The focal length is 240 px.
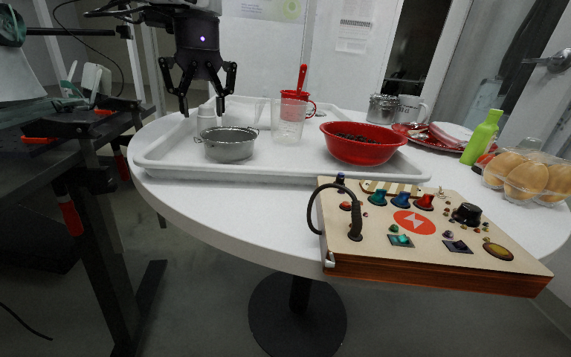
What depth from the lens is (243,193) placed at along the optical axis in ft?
1.070

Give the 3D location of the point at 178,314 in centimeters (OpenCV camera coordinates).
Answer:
(-40.9, 52.0, 90.3)

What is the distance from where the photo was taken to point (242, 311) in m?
0.936

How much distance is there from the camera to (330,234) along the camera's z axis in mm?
220

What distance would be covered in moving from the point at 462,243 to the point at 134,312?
924 mm

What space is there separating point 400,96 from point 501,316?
105.7cm

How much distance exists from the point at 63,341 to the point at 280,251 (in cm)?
103.6

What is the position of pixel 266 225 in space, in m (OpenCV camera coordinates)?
(-0.022, 0.054, 0.269)

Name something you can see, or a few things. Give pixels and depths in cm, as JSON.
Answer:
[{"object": "wooden board", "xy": [423, 221], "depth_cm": 25.4}, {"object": "green bottle", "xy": [479, 135], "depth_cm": 48.7}, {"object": "red bowl", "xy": [353, 152], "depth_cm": 40.6}, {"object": "silver pot", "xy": [232, 140], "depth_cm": 47.2}]

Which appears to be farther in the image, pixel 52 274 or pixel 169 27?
pixel 52 274

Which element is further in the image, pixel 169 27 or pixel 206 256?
pixel 206 256

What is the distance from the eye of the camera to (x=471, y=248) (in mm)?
222

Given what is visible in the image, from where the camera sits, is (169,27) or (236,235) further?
(169,27)

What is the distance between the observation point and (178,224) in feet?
0.943

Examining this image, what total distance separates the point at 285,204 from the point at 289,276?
0.882 m

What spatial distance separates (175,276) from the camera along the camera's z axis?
1051mm

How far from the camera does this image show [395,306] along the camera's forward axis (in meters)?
1.019

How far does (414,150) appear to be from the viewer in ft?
1.895
